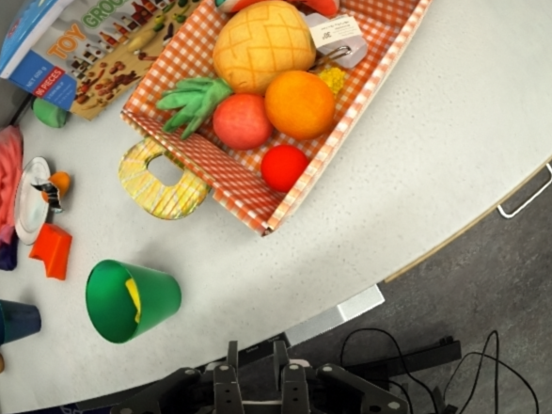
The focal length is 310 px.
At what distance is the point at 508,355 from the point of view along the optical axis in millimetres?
841

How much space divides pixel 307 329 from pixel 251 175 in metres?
0.18

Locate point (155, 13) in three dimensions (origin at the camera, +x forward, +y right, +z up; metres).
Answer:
(0.287, -0.135, 0.226)

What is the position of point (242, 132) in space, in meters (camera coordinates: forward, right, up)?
(0.250, -0.028, 0.063)

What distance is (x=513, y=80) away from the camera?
0.23 m

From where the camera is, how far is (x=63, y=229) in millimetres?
391

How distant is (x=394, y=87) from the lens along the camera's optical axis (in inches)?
10.49

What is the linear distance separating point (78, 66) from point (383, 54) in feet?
1.17

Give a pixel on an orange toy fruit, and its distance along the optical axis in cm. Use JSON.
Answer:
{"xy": [289, 99], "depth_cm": 21.7}

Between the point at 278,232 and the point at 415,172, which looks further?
the point at 278,232

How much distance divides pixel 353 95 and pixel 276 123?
0.09m

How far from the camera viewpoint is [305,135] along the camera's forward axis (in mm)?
235

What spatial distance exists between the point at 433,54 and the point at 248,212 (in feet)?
0.81

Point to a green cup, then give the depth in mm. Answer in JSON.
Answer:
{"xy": [119, 305], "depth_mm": 285}

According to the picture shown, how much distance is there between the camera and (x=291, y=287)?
273 millimetres

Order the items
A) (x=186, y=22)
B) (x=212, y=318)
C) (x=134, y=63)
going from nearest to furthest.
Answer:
(x=186, y=22) → (x=212, y=318) → (x=134, y=63)

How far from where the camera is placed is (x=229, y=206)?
192 mm

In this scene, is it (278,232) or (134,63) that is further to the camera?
(134,63)

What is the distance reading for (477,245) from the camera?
37.51 inches
